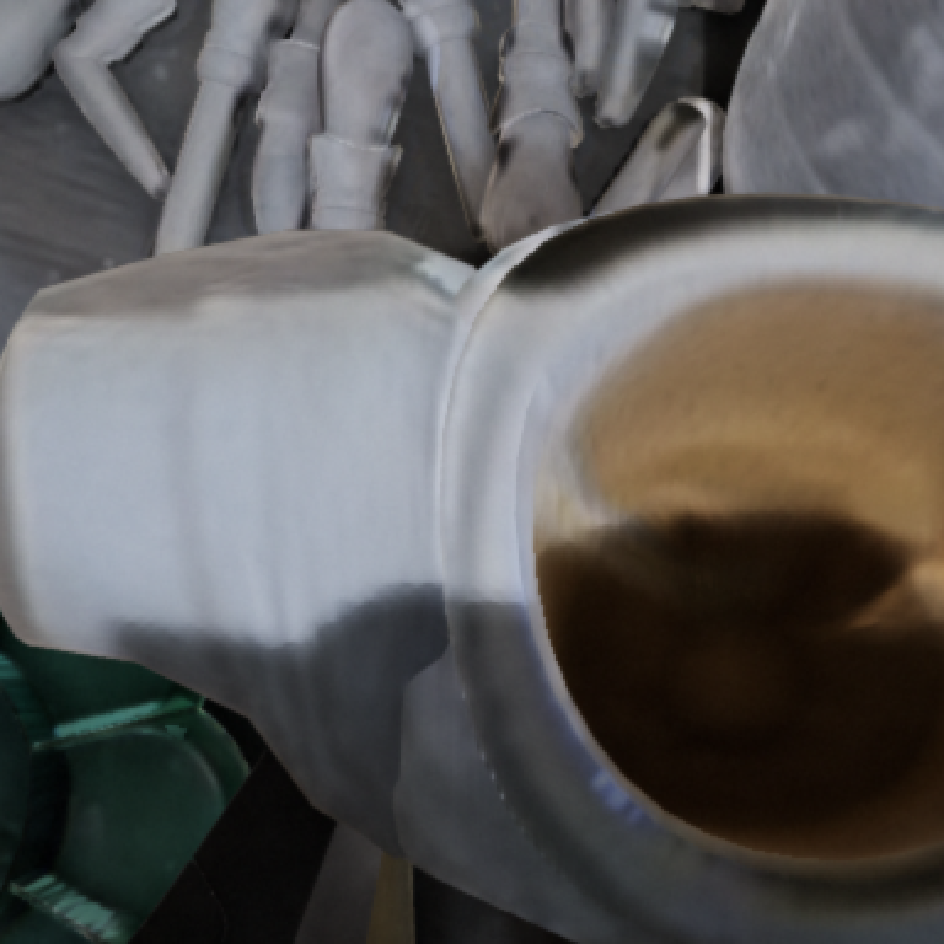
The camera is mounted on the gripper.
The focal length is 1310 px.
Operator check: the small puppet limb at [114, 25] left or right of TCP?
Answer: Left
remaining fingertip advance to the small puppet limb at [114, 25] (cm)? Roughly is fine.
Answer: 14 centimeters
